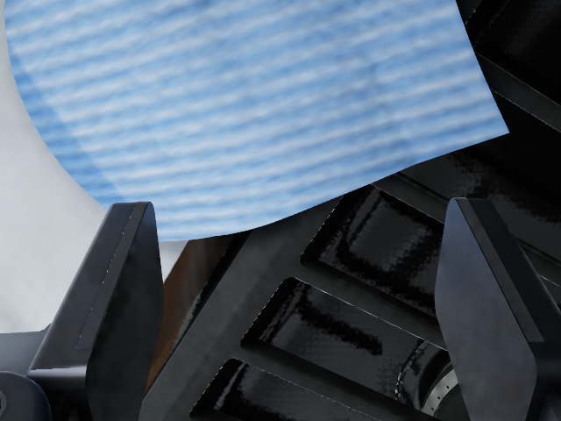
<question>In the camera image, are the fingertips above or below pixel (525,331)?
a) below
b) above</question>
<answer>b</answer>
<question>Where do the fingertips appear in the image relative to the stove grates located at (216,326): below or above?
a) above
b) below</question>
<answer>a</answer>
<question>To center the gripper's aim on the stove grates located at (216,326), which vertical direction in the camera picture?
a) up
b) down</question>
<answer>b</answer>
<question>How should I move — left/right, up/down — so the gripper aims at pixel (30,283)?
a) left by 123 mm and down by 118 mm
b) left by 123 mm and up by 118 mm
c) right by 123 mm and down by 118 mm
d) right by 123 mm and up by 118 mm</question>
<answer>a</answer>
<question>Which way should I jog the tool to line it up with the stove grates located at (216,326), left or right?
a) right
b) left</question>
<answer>b</answer>
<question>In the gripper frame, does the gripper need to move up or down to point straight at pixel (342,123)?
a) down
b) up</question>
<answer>a</answer>
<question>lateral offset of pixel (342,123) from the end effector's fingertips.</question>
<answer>Right by 18 mm.</answer>
